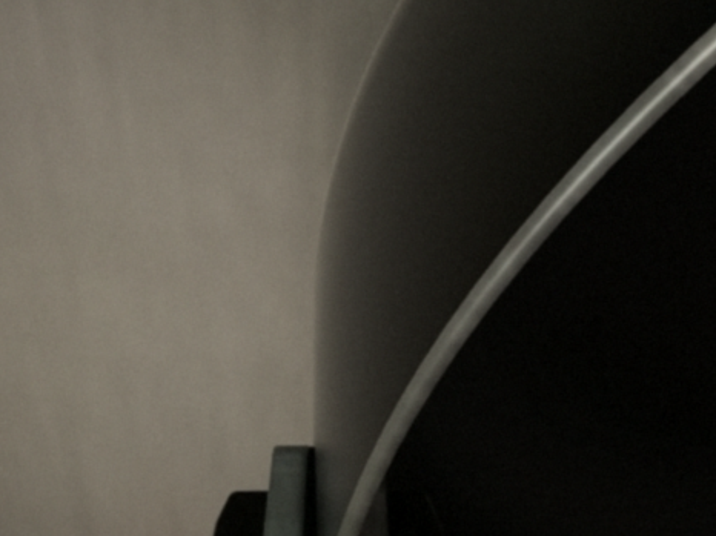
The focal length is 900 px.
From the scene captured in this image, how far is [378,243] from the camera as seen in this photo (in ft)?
0.327

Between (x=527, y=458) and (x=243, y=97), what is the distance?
114 mm

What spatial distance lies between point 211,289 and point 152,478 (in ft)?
0.240

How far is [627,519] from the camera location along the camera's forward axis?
0.241 metres

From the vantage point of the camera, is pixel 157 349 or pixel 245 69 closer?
pixel 245 69

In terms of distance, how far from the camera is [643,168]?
7.29 inches

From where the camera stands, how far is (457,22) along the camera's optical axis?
101 millimetres

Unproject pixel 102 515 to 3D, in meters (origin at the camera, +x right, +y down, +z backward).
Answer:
(-0.078, 0.076, -0.275)

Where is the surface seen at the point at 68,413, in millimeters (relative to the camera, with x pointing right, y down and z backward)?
(-81, 41, -250)

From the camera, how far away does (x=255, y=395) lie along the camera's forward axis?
24.8 cm

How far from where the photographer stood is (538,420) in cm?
22.6

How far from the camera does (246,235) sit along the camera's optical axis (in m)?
0.218

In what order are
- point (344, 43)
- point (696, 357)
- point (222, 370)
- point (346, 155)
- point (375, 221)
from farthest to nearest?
point (222, 370)
point (696, 357)
point (344, 43)
point (346, 155)
point (375, 221)

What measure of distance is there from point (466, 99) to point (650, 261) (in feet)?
0.406

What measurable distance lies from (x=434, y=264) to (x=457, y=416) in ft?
0.456

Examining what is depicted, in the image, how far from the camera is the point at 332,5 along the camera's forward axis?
0.607 ft

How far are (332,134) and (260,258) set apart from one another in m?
0.039

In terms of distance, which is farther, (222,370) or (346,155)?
(222,370)

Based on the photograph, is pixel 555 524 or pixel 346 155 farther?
pixel 555 524

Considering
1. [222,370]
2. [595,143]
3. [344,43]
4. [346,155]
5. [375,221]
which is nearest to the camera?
[595,143]

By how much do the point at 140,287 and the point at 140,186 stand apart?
30 millimetres

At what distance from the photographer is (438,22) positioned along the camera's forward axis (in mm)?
107

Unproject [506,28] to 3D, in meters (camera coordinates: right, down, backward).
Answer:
(0.015, -0.024, -0.088)
